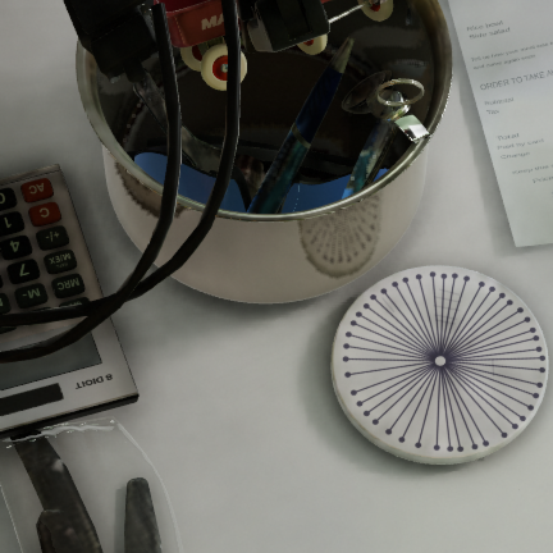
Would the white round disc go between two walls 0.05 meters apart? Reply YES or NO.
NO
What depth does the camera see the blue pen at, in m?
1.82 meters
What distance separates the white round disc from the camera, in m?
1.83 meters
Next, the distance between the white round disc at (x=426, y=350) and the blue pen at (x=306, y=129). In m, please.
0.12 meters
